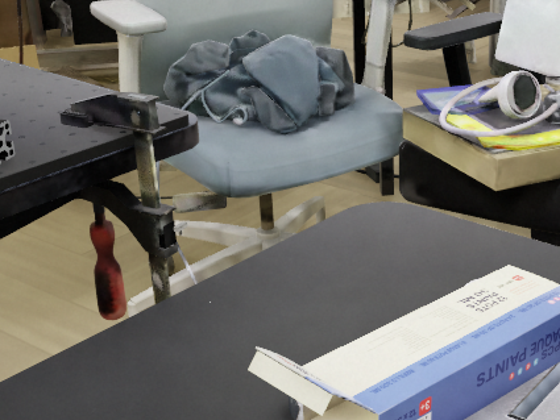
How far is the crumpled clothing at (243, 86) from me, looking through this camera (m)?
2.13 meters.
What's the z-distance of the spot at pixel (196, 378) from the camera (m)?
0.78 meters.
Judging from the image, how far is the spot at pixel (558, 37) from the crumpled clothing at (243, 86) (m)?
0.63 meters.
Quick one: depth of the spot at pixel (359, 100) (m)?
2.19 meters.
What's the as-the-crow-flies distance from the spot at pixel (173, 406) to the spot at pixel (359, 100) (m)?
1.51 meters.
